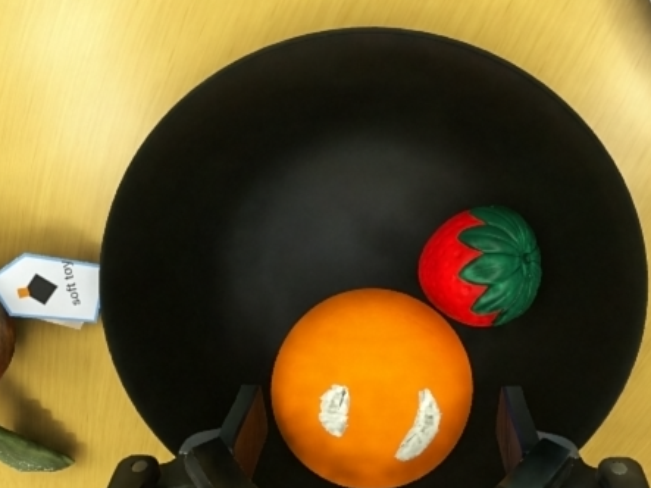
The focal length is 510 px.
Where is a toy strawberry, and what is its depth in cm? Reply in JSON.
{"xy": [501, 284], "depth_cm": 15.9}
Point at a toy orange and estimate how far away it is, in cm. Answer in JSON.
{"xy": [360, 352], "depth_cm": 15.8}
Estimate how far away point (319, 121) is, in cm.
16.6
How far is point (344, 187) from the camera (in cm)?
18.7
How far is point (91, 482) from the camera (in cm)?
26.3
